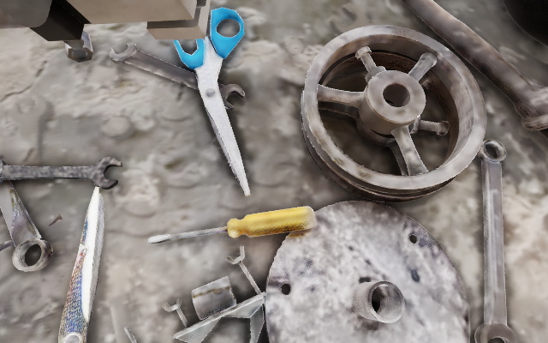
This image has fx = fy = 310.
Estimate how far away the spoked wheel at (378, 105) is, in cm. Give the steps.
Actual size ≈ 14.7 cm
Endpoints: (304, 84), (484, 136)
Size in the image = √((484 − 304)² + (136 − 84)²) = 187 px
Depth = focal length × actual size / size in the image = 310 × 14.7 / 187 = 24.4 cm
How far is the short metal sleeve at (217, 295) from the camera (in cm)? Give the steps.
Actual size ≈ 2.7 cm
Endpoints: (194, 306), (232, 290)
Size in the image = √((232 − 194)² + (306 − 290)²) = 41 px
Depth = focal length × actual size / size in the image = 310 × 2.7 / 41 = 20.4 cm
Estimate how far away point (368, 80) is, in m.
0.26
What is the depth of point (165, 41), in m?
0.30
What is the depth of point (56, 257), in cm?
22.9
